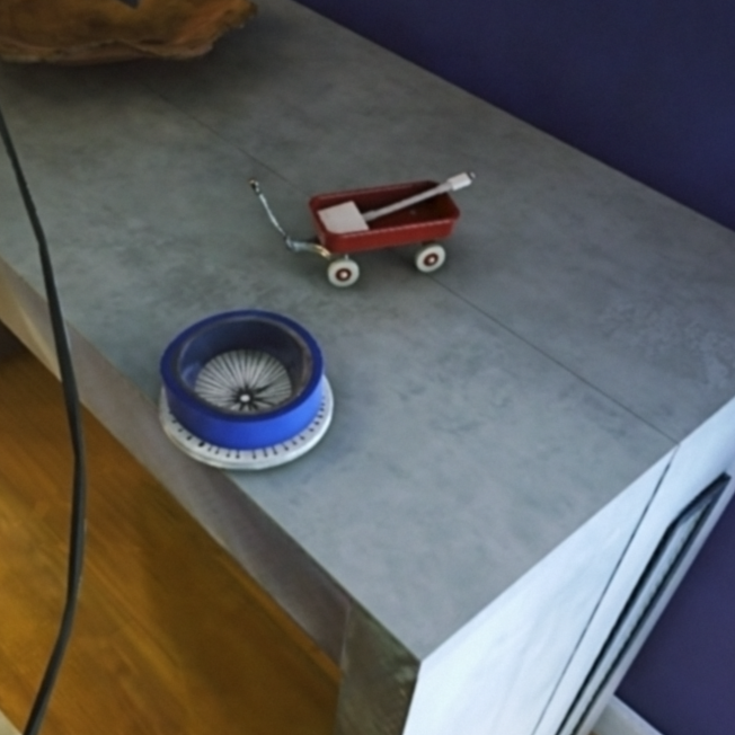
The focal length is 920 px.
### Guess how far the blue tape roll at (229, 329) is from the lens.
about 56.7cm

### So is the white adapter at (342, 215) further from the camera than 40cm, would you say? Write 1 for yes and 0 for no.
1

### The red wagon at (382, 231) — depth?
about 62.8cm

